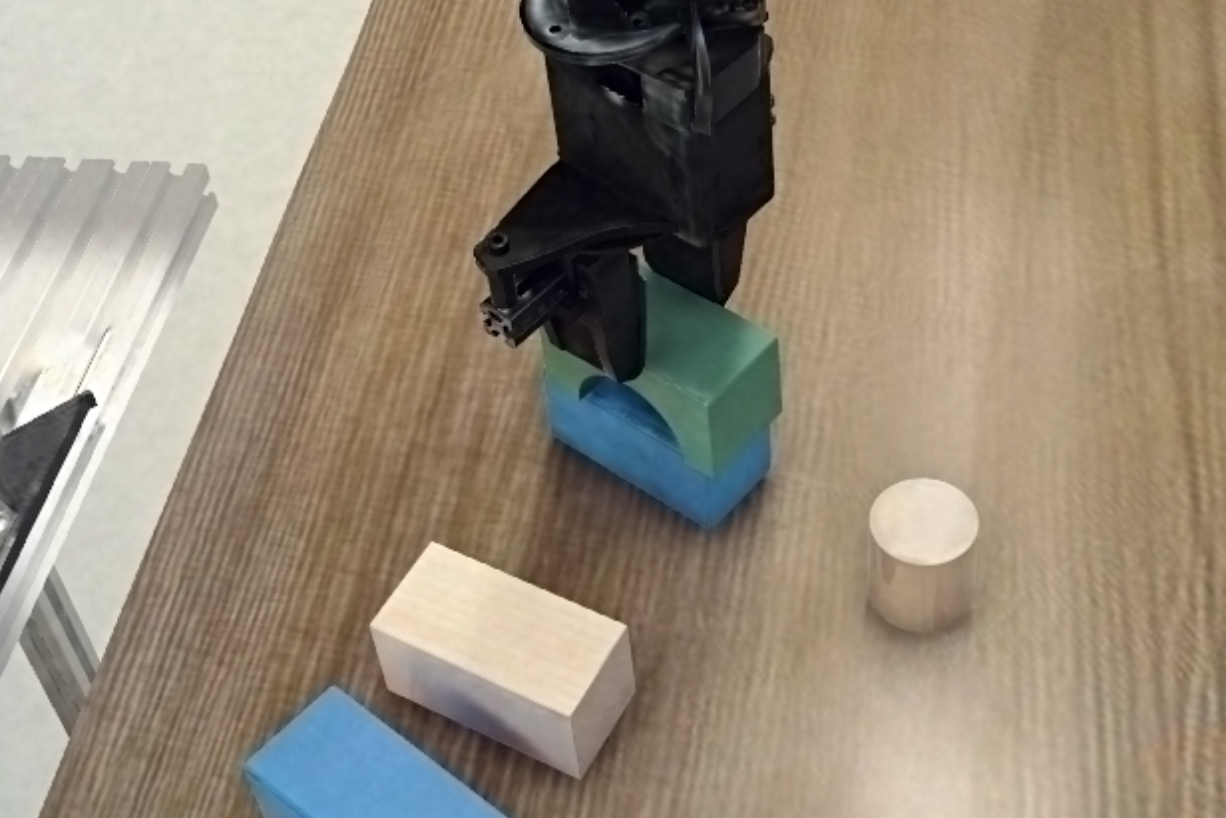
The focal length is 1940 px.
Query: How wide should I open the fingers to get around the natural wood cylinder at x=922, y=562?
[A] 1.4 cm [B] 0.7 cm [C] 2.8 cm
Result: [C] 2.8 cm
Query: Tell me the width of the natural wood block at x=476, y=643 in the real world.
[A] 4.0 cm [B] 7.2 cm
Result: [A] 4.0 cm
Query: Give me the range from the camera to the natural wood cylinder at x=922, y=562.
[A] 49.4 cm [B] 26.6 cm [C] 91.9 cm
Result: [A] 49.4 cm
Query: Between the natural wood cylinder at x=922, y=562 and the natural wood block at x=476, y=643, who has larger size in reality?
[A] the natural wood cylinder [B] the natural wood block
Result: [B] the natural wood block
